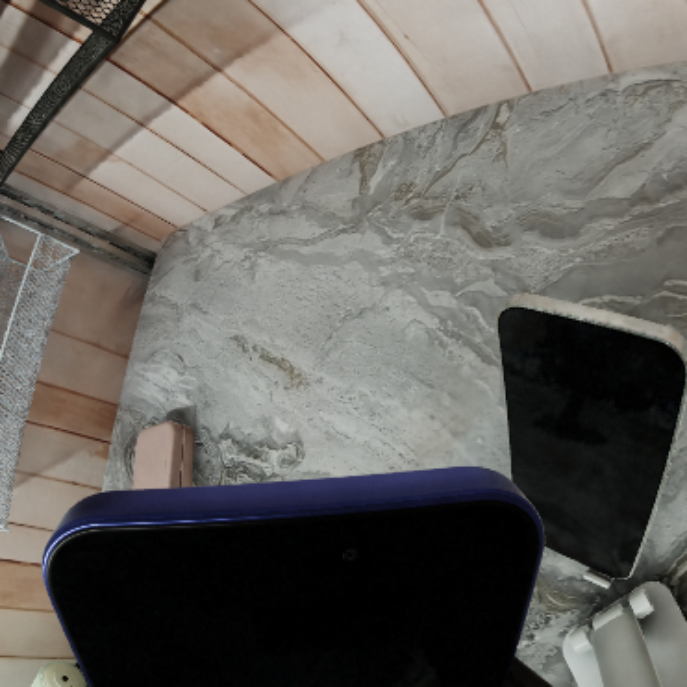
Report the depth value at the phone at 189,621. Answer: Along the camera's viewing axis, the phone at 189,621 is 0.058 metres out.
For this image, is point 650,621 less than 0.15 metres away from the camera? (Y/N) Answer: N
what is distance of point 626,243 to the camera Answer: The distance between the lens and point 626,243 is 0.277 metres.
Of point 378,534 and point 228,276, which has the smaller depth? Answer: Of point 378,534 and point 228,276, the one in front from the camera's view is point 378,534.
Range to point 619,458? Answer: Point 619,458 sits 0.168 metres from the camera.
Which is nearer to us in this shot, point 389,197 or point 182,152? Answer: Depth-wise, of point 389,197 and point 182,152, the nearer is point 389,197.
